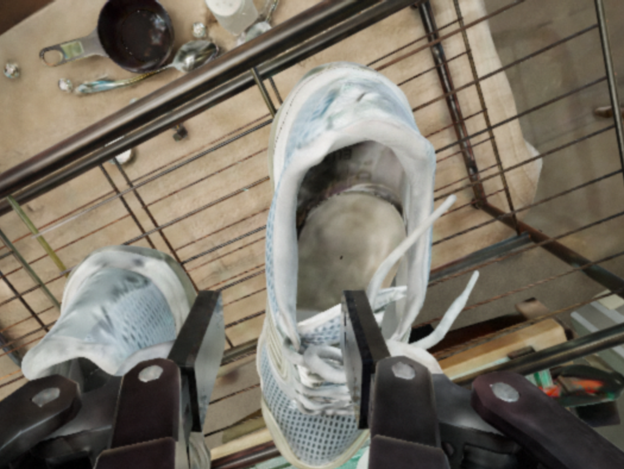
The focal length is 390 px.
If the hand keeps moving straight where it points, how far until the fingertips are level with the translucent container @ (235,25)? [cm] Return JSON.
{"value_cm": 38.3}
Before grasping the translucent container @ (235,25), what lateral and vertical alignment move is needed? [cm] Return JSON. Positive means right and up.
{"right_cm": -6.0, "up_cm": 14.1}
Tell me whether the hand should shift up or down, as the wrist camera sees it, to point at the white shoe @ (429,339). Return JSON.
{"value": "down"}
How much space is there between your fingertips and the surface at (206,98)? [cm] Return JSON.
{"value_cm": 32.0}
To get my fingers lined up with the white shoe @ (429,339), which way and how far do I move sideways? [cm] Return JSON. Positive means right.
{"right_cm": 6.3}
